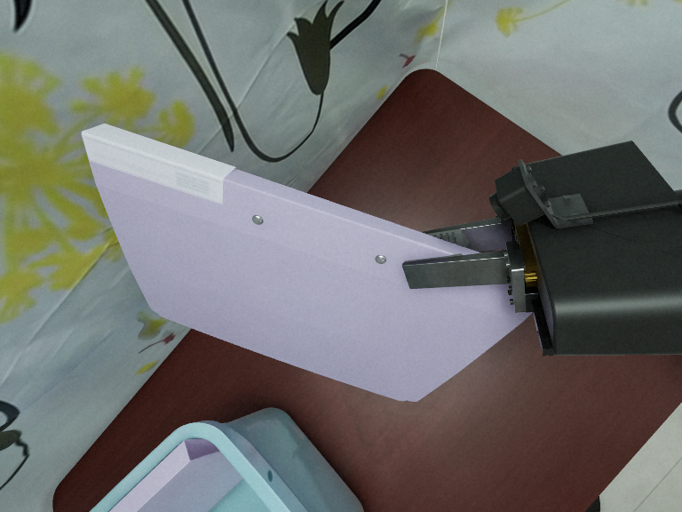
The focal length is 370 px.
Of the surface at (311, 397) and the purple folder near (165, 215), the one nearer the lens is the purple folder near (165, 215).
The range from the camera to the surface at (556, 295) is 0.182 m.
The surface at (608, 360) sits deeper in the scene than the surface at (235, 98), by 0.170 m.
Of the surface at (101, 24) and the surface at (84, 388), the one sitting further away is the surface at (84, 388).
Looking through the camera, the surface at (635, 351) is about 0.182 m away.
